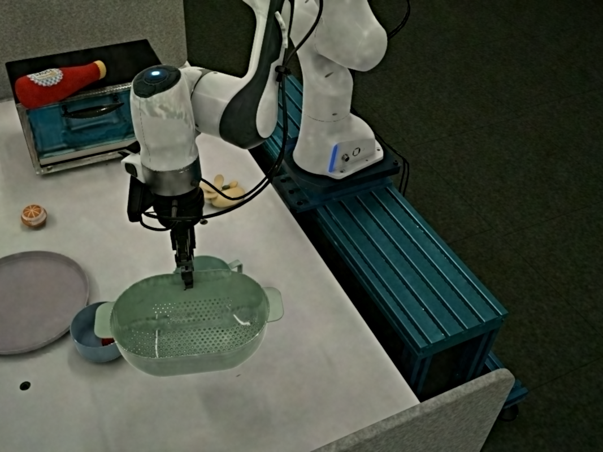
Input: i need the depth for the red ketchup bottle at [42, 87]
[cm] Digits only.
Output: 142
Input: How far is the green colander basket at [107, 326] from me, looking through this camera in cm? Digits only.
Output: 103
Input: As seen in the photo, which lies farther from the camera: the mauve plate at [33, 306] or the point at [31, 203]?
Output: point at [31, 203]
